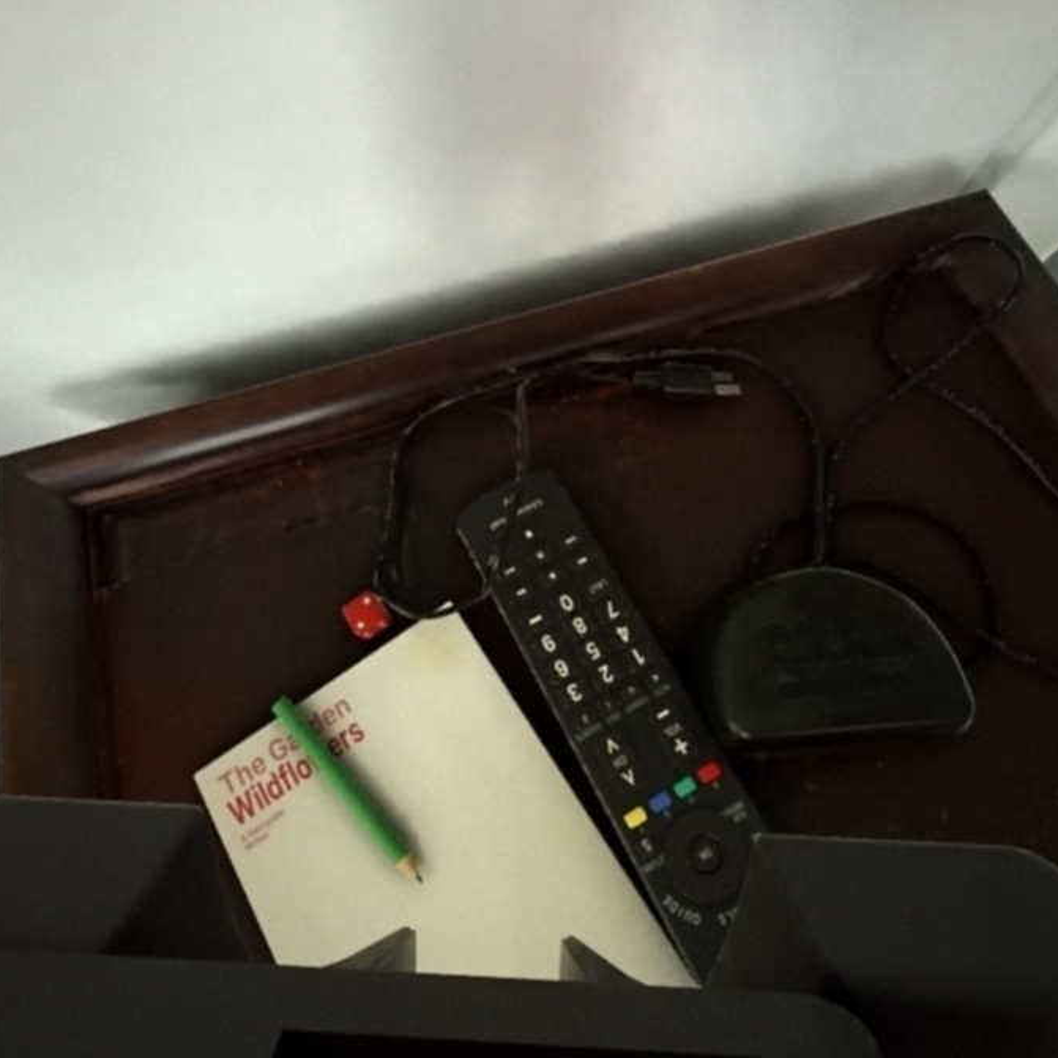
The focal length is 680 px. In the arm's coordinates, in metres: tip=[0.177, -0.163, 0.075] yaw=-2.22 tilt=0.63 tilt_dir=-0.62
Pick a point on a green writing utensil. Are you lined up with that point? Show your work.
Green writing utensil: at (366, 814)
Where the gripper would land, going straight down: (502, 843)
Gap right in the image ≈ -0.052 m
Gap up in the image ≈ 0.008 m
Image right, in the arm's axes = (cos(yaw), sin(yaw)) = (cos(-2.22), sin(-2.22)) = (-0.605, -0.797)
Image up, in the arm's axes = (-sin(yaw), cos(yaw)) = (0.797, -0.605)
Move = gap right * image right + gap up * image up = -0.052 * (-0.605, -0.797) + 0.008 * (0.797, -0.605) = (0.038, 0.037) m
New position = tip + move = (0.177, -0.163) + (0.038, 0.037) = (0.215, -0.126) m
Length of the move = sqrt(0.038^2 + 0.037^2) = 0.053 m
Lined up (within 0.02 m)? 0.053 >= 0.02, so no
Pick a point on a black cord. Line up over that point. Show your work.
Black cord: at (893, 577)
Where the gripper would land, going straight down: (502, 843)
Gap right in the image ≈ 0.159 m
Gap up in the image ≈ 0.106 m
Image right, in the arm's axes = (cos(yaw), sin(yaw)) = (cos(-2.22), sin(-2.22)) = (-0.605, -0.797)
Image up, in the arm's axes = (-sin(yaw), cos(yaw)) = (0.797, -0.605)
Move = gap right * image right + gap up * image up = 0.159 * (-0.605, -0.797) + 0.106 * (0.797, -0.605) = (-0.012, -0.191) m
New position = tip + move = (0.177, -0.163) + (-0.012, -0.191) = (0.165, -0.354) m
Length of the move = sqrt((-0.012)^2 + (-0.191)^2) = 0.191 m
Already lined up (within 0.02 m)? 0.191 >= 0.02, so no
